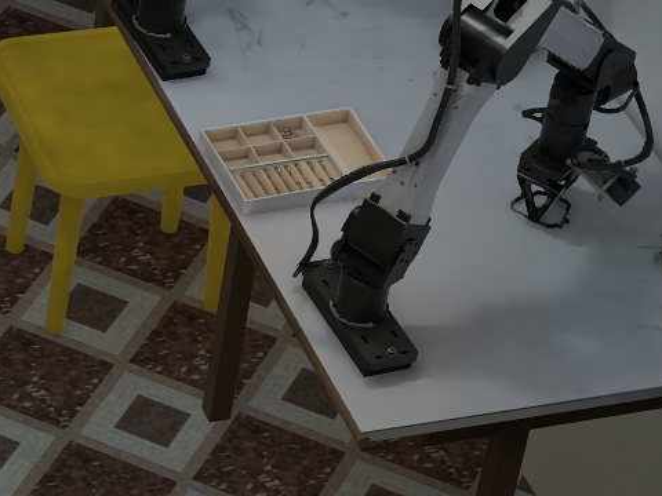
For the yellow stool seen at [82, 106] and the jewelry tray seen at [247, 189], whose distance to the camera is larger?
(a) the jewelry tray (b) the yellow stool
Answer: (b)
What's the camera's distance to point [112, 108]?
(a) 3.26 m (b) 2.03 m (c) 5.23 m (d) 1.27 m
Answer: (c)
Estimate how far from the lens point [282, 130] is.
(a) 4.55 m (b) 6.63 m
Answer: (a)
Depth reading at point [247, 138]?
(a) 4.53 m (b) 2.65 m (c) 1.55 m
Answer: (a)
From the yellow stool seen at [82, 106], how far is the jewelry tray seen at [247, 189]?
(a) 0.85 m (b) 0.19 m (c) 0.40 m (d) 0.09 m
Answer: (a)
